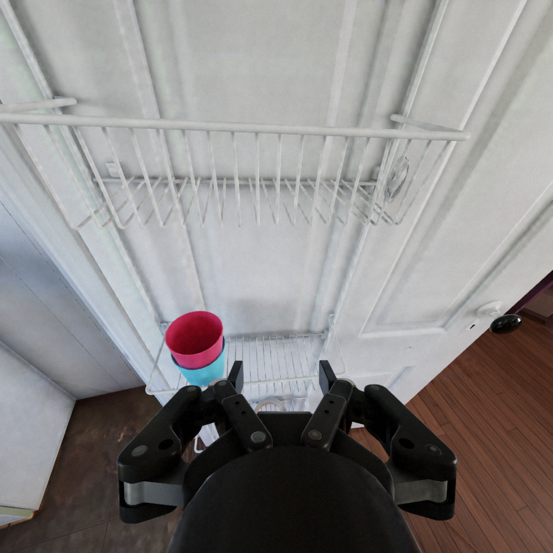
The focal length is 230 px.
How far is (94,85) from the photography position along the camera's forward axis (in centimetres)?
19.1

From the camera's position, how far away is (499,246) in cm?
37.7

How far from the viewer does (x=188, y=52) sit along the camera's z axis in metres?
0.187

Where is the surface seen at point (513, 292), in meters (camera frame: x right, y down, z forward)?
(0.478, 0.033, 0.457)

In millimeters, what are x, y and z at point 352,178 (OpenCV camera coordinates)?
(91, -117, 271)

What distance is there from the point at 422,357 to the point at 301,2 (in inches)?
27.92

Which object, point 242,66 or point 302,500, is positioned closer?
point 302,500

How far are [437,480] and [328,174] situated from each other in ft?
0.887

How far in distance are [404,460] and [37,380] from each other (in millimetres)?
1241

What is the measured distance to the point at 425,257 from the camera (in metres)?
0.369

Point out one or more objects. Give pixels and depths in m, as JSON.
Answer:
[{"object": "pink cup", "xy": [195, 346], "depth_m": 0.375}]

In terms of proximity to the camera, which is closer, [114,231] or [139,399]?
[114,231]

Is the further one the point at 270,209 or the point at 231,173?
the point at 231,173

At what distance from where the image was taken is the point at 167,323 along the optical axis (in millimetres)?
391

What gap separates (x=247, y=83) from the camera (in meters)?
0.203

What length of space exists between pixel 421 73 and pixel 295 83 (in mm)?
106

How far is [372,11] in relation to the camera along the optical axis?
7.36 inches

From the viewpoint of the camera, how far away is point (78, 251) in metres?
0.334
